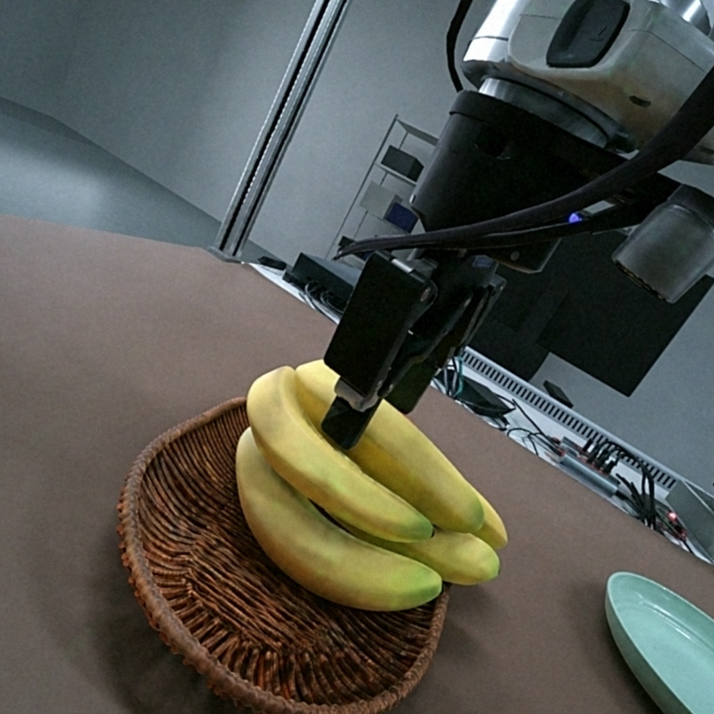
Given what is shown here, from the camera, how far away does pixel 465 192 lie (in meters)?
0.198

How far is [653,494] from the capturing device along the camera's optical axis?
73.9 cm

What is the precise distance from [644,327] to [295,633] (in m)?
1.216

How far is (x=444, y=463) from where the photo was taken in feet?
0.916

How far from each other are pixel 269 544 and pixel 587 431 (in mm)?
1042

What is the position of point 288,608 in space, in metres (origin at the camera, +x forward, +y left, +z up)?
(0.258, 0.037, -0.136)

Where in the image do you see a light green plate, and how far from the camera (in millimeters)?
[688, 651], 430 millimeters

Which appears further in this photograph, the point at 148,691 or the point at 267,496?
the point at 267,496

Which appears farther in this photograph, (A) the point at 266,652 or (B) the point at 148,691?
(A) the point at 266,652

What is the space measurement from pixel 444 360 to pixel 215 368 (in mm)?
280

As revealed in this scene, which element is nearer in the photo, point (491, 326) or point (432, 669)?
point (432, 669)

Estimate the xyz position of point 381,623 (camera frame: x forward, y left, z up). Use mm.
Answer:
(274, -15, -154)

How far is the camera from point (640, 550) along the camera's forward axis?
2.019 ft

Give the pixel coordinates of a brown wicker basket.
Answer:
(359, 691)

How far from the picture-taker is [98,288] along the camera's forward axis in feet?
1.704

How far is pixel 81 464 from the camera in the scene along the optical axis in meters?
0.289

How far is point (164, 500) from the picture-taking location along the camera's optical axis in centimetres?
26.9

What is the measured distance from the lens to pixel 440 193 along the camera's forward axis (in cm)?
20.6

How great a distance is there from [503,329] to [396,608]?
6.531ft
